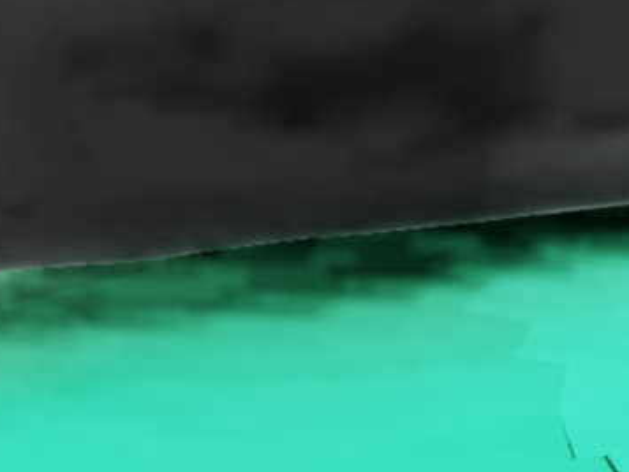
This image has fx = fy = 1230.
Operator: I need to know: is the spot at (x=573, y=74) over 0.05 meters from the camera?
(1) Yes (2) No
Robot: 1
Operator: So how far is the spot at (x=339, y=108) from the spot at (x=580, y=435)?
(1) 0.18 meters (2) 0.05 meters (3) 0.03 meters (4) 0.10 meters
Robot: 3
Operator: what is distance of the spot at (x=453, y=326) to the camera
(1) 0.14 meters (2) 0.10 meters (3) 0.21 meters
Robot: 2
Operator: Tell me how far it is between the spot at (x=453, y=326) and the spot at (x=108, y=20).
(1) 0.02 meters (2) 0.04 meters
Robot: 2
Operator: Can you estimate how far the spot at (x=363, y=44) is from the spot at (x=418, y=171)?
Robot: 0.01 meters
